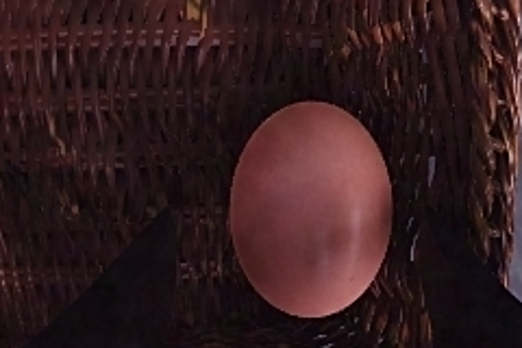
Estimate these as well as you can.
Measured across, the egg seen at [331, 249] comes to 4.2 cm.
